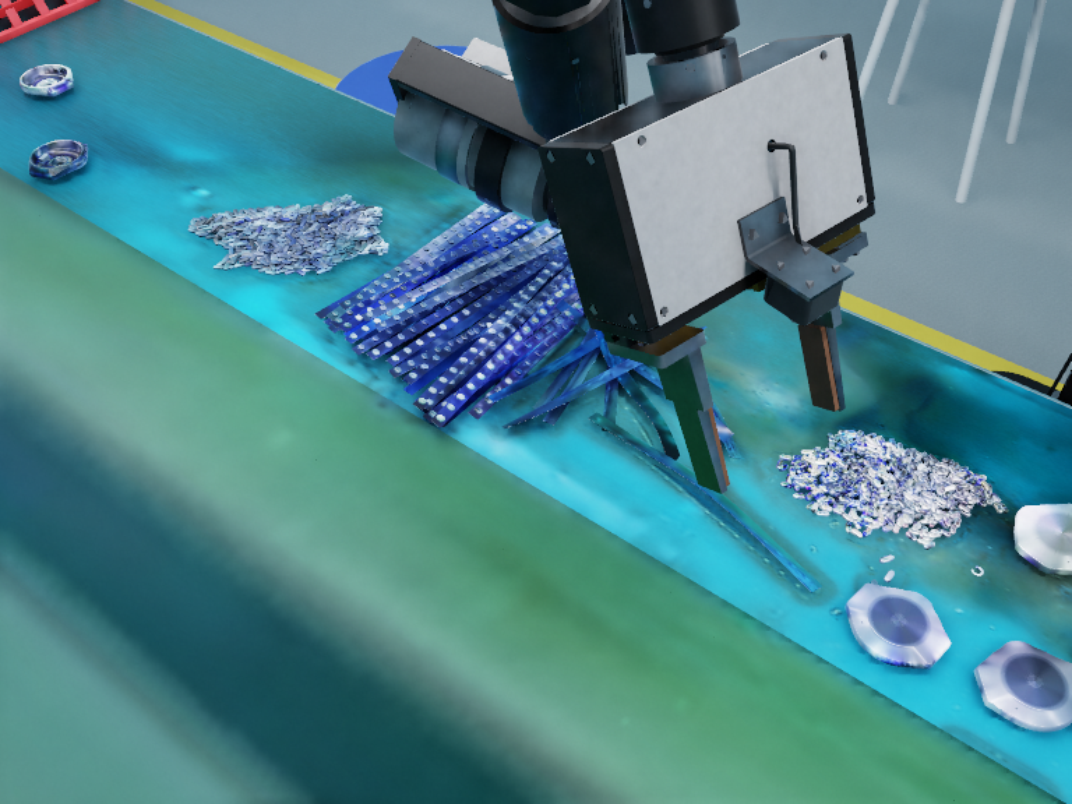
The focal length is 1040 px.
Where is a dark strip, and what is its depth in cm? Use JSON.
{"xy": [669, 448], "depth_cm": 68.1}
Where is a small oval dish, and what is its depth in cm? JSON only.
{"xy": [62, 152], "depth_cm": 93.8}
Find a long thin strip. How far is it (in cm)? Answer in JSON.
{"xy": [799, 574], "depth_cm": 61.0}
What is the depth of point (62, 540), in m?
0.643
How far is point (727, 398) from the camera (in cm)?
71.4
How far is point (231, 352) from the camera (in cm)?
75.9
